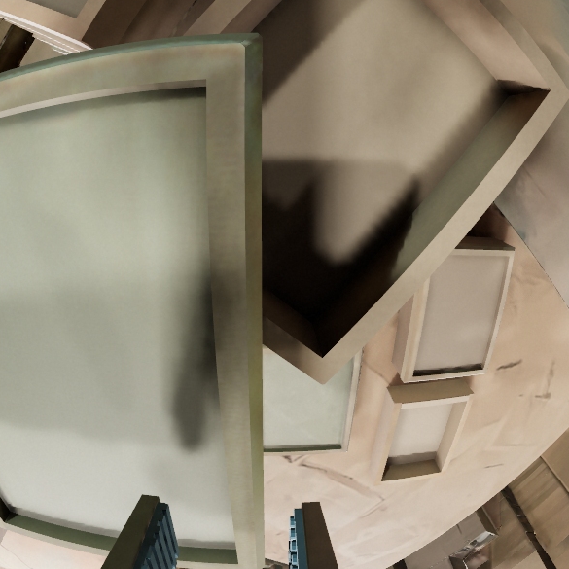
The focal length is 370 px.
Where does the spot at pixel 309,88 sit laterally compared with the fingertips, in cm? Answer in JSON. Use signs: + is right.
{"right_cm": 2.8}
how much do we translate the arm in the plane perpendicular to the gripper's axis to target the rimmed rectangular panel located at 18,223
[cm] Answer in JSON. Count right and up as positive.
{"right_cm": -5.1, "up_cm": 8.3}
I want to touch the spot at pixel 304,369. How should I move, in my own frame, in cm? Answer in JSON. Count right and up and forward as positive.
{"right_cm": 2.5, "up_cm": 2.0, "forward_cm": 7.3}
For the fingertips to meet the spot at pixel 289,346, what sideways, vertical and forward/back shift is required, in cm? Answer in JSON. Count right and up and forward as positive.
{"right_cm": 1.8, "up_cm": 3.1, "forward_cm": 7.1}
